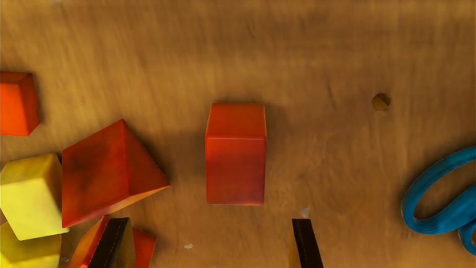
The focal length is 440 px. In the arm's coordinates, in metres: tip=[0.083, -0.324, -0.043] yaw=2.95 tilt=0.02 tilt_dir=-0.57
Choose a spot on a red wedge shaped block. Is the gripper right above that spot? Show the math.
Red wedge shaped block: at (108, 187)
Spot straight below the gripper: (218, 176)
Error right in the image ~ -0.053 m
Error up in the image ~ -0.011 m
Image right, in the arm's axes = (cos(yaw), sin(yaw)) = (cos(2.95), sin(2.95)) = (-0.982, 0.190)
Image up, in the arm's axes = (-sin(yaw), cos(yaw)) = (-0.190, -0.982)
Move = error right * image right + error up * image up = -0.053 * (-0.982, 0.190) + (-0.011) * (-0.190, -0.982) = (0.054, 0.001) m
New position = tip + move = (0.083, -0.324) + (0.054, 0.001) = (0.137, -0.323) m
Length of the move = sqrt(0.054**2 + 0.001**2) = 0.054 m
Lined up (within 0.02 m)? 0.054 >= 0.02, so no
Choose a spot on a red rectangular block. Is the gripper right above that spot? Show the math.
Red rectangular block: at (238, 123)
Spot straight below the gripper: (218, 176)
Error right in the image ~ 0.008 m
Error up in the image ~ 0.020 m
Image right, in the arm's axes = (cos(yaw), sin(yaw)) = (cos(2.95), sin(2.95)) = (-0.982, 0.190)
Image up, in the arm's axes = (-sin(yaw), cos(yaw)) = (-0.190, -0.982)
Move = error right * image right + error up * image up = 0.008 * (-0.982, 0.190) + 0.020 * (-0.190, -0.982) = (-0.012, -0.018) m
New position = tip + move = (0.083, -0.324) + (-0.012, -0.018) = (0.071, -0.342) m
Length of the move = sqrt((-0.012)**2 + (-0.018)**2) = 0.022 m
Lined up (within 0.02 m)? 0.022 >= 0.02, so no
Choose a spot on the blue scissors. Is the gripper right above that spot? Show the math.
Blue scissors: at (463, 204)
Spot straight below the gripper: (218, 176)
Error right in the image ~ 0.130 m
Error up in the image ~ -0.035 m
Image right, in the arm's axes = (cos(yaw), sin(yaw)) = (cos(2.95), sin(2.95)) = (-0.982, 0.190)
Image up, in the arm's axes = (-sin(yaw), cos(yaw)) = (-0.190, -0.982)
Move = error right * image right + error up * image up = 0.130 * (-0.982, 0.190) + (-0.035) * (-0.190, -0.982) = (-0.121, 0.059) m
New position = tip + move = (0.083, -0.324) + (-0.121, 0.059) = (-0.038, -0.265) m
Length of the move = sqrt((-0.121)**2 + 0.059**2) = 0.135 m
Lined up (within 0.02 m)? 0.135 >= 0.02, so no
